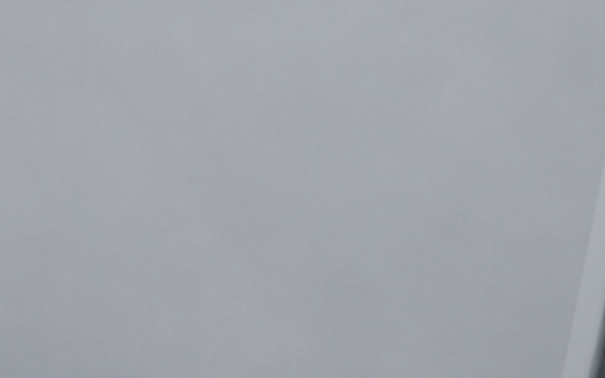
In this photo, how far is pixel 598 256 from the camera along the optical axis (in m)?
0.263

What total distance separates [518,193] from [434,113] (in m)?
0.031

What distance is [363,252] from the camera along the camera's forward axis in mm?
306

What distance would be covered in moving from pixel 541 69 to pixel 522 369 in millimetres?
107

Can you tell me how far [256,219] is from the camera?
32.0 cm

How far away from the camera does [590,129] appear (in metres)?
0.241

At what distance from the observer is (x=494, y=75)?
9.66 inches

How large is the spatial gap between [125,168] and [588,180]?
157 millimetres

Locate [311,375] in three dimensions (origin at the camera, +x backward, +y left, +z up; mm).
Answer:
(-356, -3, -67)

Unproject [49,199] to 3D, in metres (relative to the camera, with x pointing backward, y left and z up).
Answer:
(-0.368, 0.092, -0.004)

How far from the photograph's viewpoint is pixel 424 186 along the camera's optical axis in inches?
10.95

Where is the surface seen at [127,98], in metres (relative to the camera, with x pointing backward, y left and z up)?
(-0.315, 0.055, 0.028)

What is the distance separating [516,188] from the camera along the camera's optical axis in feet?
0.863

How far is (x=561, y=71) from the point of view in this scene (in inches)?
9.28

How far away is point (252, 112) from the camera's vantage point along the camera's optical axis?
0.293 meters
